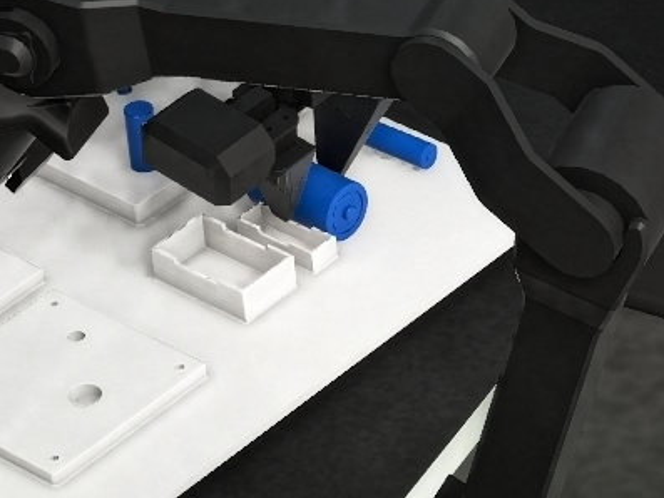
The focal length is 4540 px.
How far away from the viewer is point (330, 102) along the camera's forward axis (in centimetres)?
236.9

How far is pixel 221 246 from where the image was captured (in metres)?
2.38

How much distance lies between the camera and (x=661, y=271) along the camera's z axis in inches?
146.09

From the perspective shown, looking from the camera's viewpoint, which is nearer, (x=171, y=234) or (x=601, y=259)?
(x=601, y=259)

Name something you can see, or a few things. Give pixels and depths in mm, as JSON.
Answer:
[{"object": "large blue cylinder", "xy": [323, 189], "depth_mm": 2364}, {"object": "slim blue cylinder", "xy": [418, 152], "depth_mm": 2419}]

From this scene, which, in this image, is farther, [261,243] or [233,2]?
[261,243]

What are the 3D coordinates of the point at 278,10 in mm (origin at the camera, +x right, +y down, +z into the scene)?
(-22, -97, 1840)

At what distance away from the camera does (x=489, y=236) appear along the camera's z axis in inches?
93.43

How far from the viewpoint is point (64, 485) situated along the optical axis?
2.23 metres

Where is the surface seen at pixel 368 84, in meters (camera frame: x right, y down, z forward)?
(0.015, -0.067, 1.834)

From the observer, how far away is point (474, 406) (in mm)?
2309

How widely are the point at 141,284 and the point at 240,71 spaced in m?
0.52

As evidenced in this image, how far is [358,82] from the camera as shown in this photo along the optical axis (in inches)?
72.29

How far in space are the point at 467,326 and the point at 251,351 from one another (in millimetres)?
122

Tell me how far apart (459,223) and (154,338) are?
7.21 inches

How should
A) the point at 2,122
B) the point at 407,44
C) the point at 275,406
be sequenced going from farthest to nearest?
the point at 275,406, the point at 2,122, the point at 407,44

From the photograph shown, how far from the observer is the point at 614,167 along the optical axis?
1.80 m

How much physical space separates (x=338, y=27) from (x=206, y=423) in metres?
0.48
